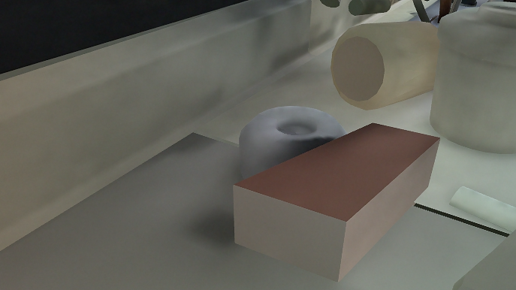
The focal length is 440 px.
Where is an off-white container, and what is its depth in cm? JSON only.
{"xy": [504, 49], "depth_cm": 27.5}
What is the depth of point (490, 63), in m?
0.286
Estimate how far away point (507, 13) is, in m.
0.293
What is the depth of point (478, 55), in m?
0.285
